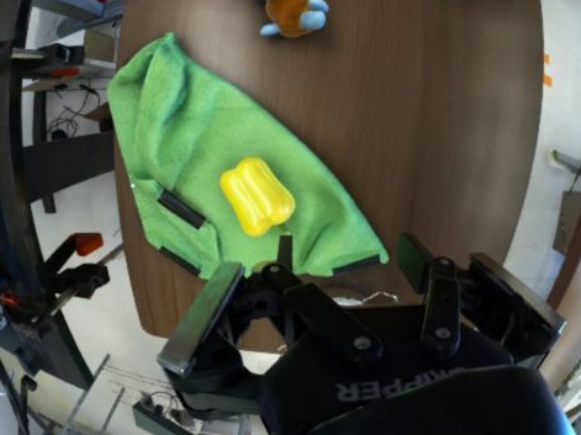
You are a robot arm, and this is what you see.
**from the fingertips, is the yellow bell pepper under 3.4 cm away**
No

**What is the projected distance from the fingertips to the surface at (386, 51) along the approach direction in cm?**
Approximately 8.9 cm

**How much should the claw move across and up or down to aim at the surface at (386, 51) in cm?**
Right by 4.8 cm, up by 14.2 cm

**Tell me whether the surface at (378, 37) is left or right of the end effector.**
Right

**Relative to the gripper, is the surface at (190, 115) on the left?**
Yes

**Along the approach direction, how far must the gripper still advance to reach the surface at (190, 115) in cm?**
Approximately 7.4 cm

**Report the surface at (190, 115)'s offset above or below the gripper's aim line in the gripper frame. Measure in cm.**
Up by 8.2 cm

